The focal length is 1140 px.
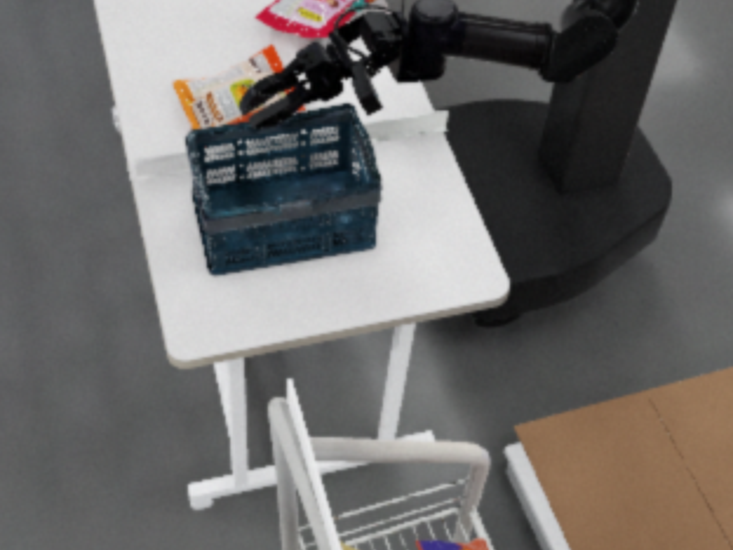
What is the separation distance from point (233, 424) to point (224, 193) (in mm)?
478

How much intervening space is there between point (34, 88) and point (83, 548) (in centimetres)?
144.8

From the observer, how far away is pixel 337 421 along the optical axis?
266.2 centimetres

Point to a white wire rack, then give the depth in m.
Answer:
(299, 464), 1.106 m

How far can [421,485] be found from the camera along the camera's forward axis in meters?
2.576

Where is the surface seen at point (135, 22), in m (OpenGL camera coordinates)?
(-0.481, 0.525, -2.345)

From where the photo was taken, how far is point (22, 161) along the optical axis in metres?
3.099

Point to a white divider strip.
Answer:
(435, 121)

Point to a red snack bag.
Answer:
(311, 12)

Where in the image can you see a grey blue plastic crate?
(261, 236)

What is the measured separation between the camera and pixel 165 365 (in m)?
2.728

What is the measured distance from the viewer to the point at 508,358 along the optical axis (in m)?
2.797

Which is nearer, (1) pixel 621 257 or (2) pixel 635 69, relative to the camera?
(2) pixel 635 69

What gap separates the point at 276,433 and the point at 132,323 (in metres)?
1.688

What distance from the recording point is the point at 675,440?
2.577m

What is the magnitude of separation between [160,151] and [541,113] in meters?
1.145

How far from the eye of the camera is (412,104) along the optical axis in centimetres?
224.5

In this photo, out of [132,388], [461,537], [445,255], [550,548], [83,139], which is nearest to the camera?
[461,537]

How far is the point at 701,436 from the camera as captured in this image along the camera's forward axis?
2.588 meters

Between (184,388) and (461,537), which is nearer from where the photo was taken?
(461,537)

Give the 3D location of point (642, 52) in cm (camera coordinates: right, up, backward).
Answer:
(58.4, 47.0, -240.8)
